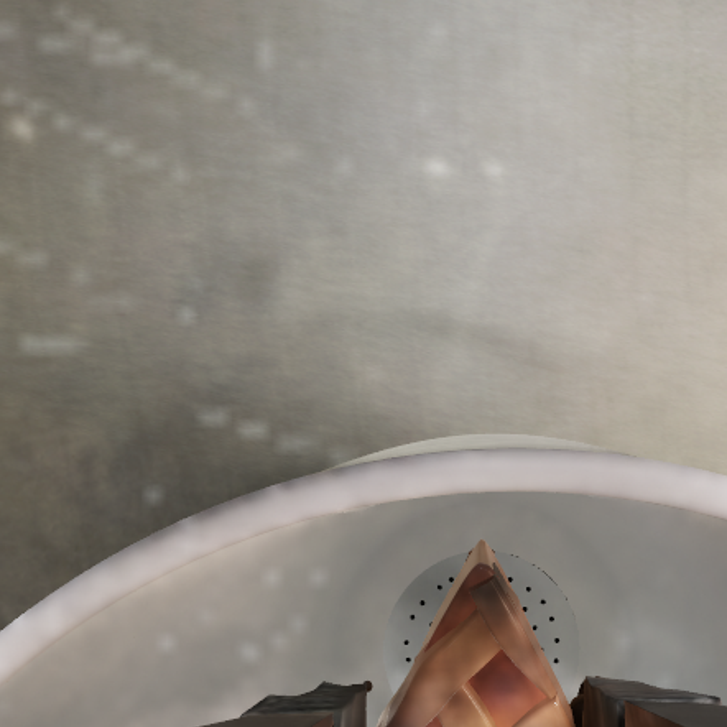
The spot at (444, 675) has a depth from the camera of 96 millimetres.
The spot at (69, 263) lies at roughly 175 millimetres from the camera.
Along the camera's viewing axis, the spot at (209, 208) is 168 millimetres out.
The camera sees the spot at (334, 433) at a depth of 161 millimetres.
From the lens, the spot at (691, 726) is about 60 millimetres away.
In this image, the depth of the spot at (405, 430) is roughly 157 millimetres.
The straight-line distance between the spot at (334, 433) and the spot at (691, 726) is 111 millimetres.
The spot at (444, 675) and the spot at (405, 430) are 69 millimetres apart.
